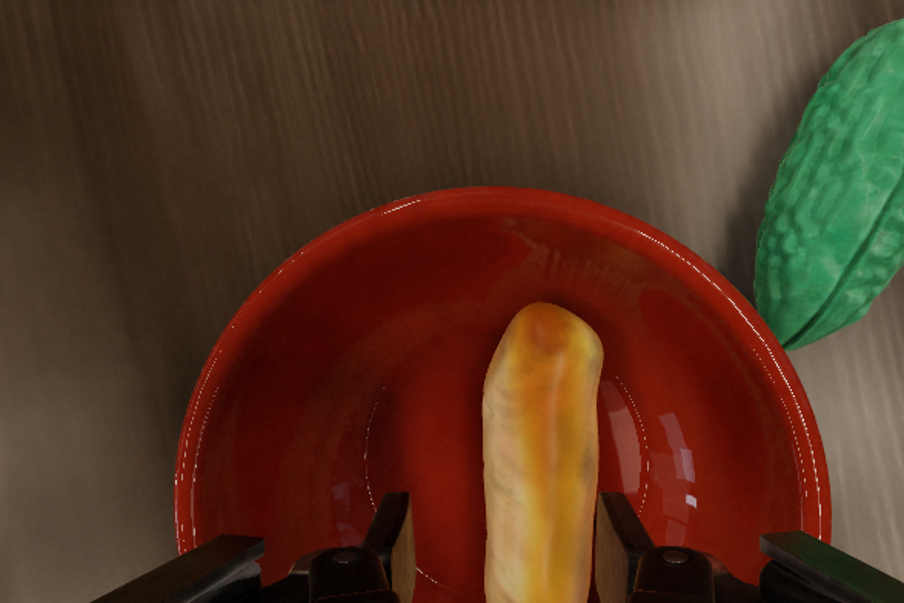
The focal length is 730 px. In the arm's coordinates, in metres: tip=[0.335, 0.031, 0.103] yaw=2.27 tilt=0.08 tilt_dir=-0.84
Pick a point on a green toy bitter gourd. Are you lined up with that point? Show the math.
Green toy bitter gourd: at (835, 259)
Going straight down, the gripper lands at: (513, 488)
Error right in the picture ≈ 0.082 m
Error up in the picture ≈ 0.062 m
Picture right, in the arm's axes = (cos(yaw), sin(yaw)) = (cos(2.27), sin(2.27)) = (-0.644, 0.765)
Picture up, in the arm's axes = (-sin(yaw), cos(yaw)) = (-0.765, -0.644)
Move = error right · picture right + error up · picture up = 0.082 · (-0.644, 0.765) + 0.062 · (-0.765, -0.644) = (-0.100, 0.023) m
Goal = tip + move = (0.335, 0.031) + (-0.100, 0.023) = (0.235, 0.054) m
Distance to move = √((-0.100)² + 0.023²) = 0.103 m
Lined up (within 0.02 m)? 0.103 ≥ 0.02, so no
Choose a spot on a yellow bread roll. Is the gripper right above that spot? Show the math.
Yellow bread roll: at (525, 374)
Going straight down, the gripper lands at: (513, 488)
Error right in the picture ≈ 0.003 m
Error up in the picture ≈ 0.031 m
Picture right, in the arm's axes = (cos(yaw), sin(yaw)) = (cos(2.27), sin(2.27)) = (-0.644, 0.765)
Picture up, in the arm's axes = (-sin(yaw), cos(yaw)) = (-0.765, -0.644)
Move = error right · picture right + error up · picture up = 0.003 · (-0.644, 0.765) + 0.031 · (-0.765, -0.644) = (-0.026, -0.018) m
Goal = tip + move = (0.335, 0.031) + (-0.026, -0.018) = (0.309, 0.013) m
Distance to move = √((-0.026)² + (-0.018)²) = 0.032 m
Lined up (within 0.02 m)? 0.032 ≥ 0.02, so no
